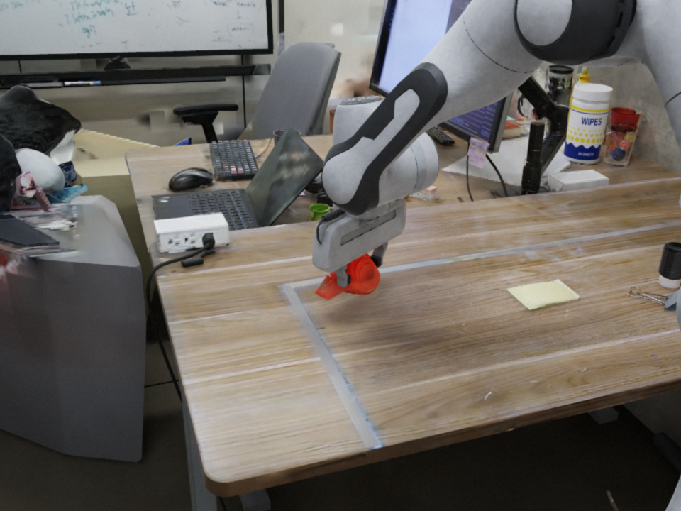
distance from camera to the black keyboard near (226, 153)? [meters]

2.13 m

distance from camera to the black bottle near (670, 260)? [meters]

1.33 m

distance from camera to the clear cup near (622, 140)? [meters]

2.10 m

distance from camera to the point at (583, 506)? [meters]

2.04 m

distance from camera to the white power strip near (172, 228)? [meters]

1.46 m

